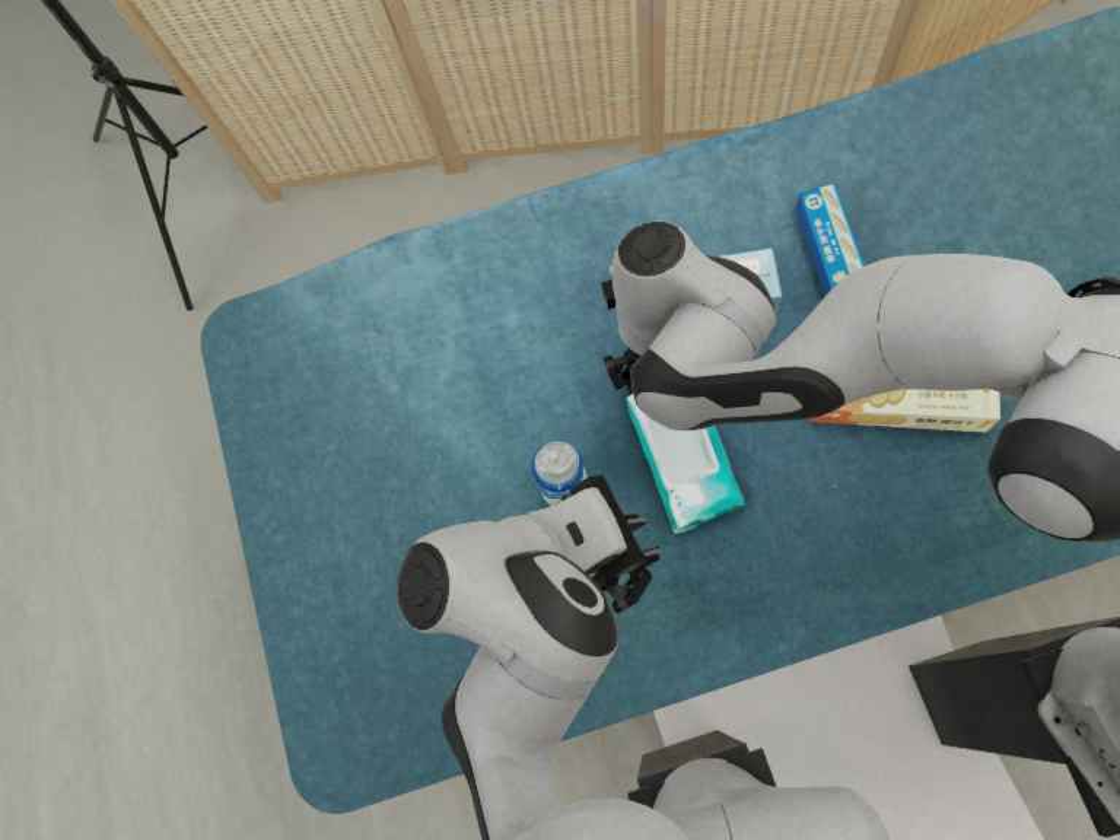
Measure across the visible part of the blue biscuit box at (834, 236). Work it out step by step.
Actual size: about 6.0 cm
Edges: (808, 245), (851, 231)
Apparent size = sqrt((851 - 808)^2 + (245 - 231)^2) = 45 px
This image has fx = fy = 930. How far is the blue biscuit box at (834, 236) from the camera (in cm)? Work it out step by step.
Distance from the camera = focal length * actual size / apparent size = 930 * 6.0 / 45 = 124.0 cm
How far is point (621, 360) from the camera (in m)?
1.168
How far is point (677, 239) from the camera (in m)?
0.942
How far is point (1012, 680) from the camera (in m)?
1.208
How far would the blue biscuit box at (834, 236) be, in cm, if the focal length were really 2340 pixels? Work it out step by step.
Distance from the camera = focal length * actual size / apparent size = 2340 * 6.0 / 45 = 312.0 cm
